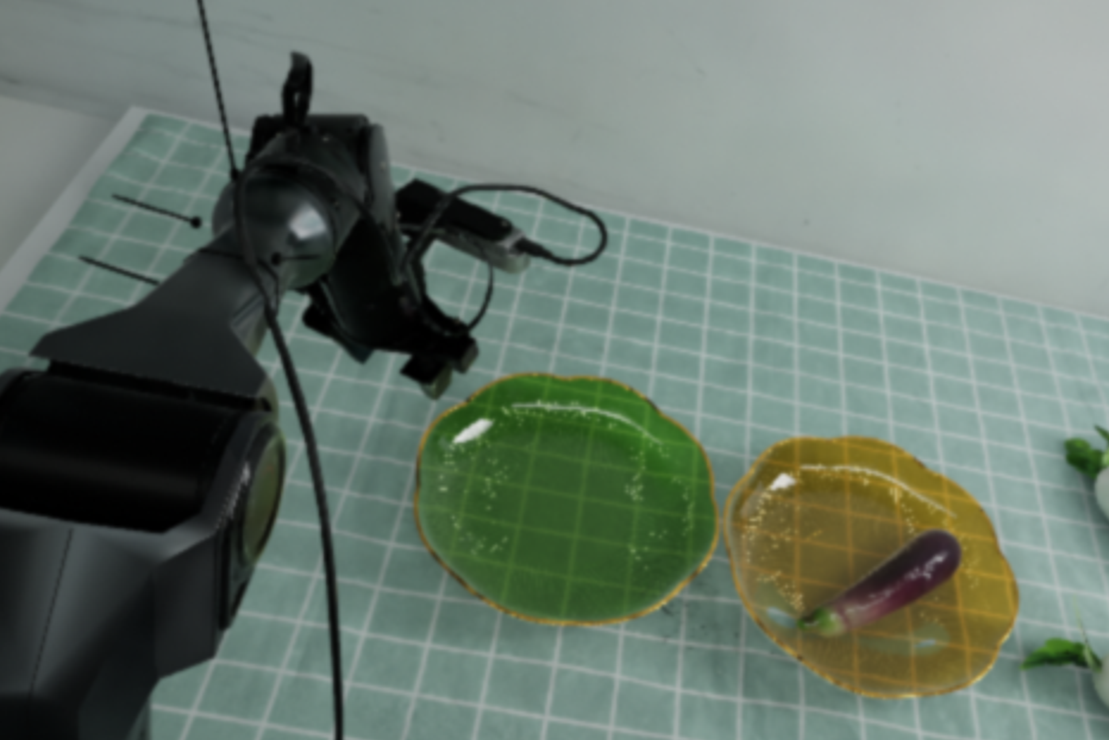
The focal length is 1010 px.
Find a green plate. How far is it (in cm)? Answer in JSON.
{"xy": [524, 531], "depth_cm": 81.6}
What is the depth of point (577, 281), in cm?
102.1
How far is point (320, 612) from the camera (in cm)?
74.2
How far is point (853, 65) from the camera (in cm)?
96.0
